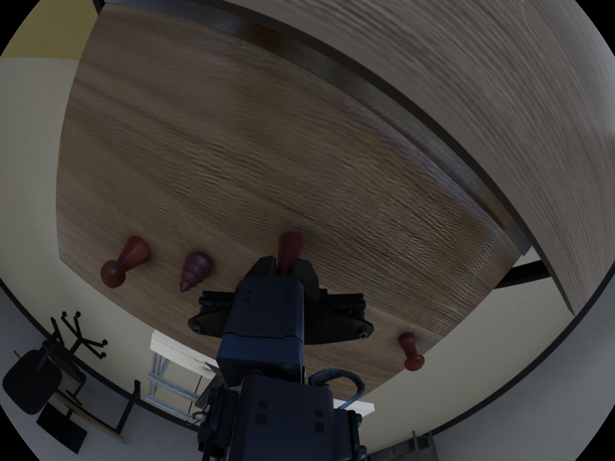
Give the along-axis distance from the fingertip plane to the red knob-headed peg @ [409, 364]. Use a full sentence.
Ignoring sideways offset, the red knob-headed peg @ [409, 364] is ahead of the fingertips along the gripper's pointing direction by 1.3 cm.

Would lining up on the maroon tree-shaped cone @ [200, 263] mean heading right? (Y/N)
N

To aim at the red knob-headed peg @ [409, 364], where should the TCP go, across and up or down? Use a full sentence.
To face the red knob-headed peg @ [409, 364] head-on, the hand should translate 14.6 cm right and 16.2 cm down.

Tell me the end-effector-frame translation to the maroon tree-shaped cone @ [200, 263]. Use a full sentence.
It's 9.8 cm left, 3.2 cm down and 5.3 cm forward in the gripper's frame.

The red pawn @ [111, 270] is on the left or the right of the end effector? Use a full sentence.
From the hand's current position, the red pawn @ [111, 270] is to the left.

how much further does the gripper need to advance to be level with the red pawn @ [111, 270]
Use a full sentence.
The along-axis distance from the fingertips to the red pawn @ [111, 270] works out to 0.8 cm.

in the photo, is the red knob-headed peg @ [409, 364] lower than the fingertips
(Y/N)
Y.

